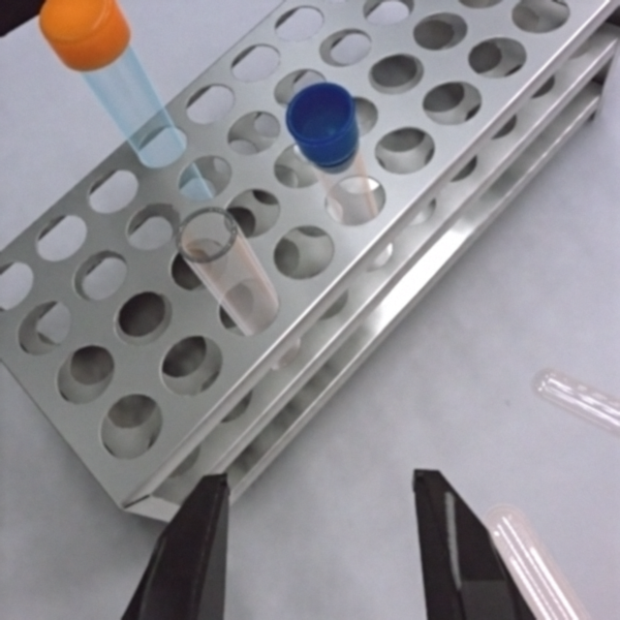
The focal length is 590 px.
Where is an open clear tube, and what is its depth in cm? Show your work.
Position in the image: (234, 266)
Endpoints: (207, 287), (252, 251)
Size in pixels = √((252 - 207)² + (287 - 251)²) = 58 px
True size ≈ 1.5 cm
Distance from the camera = focal length · true size / size in pixels = 590 · 1.5 / 58 = 15.3 cm
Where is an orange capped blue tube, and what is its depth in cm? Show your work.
Position in the image: (139, 110)
Endpoints: (115, 123), (159, 98)
Size in pixels = √((159 - 115)² + (123 - 98)²) = 51 px
True size ≈ 1.6 cm
Distance from the camera = focal length · true size / size in pixels = 590 · 1.6 / 51 = 18.5 cm
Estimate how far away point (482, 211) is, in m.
0.24
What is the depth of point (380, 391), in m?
0.23
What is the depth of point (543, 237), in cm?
24.6
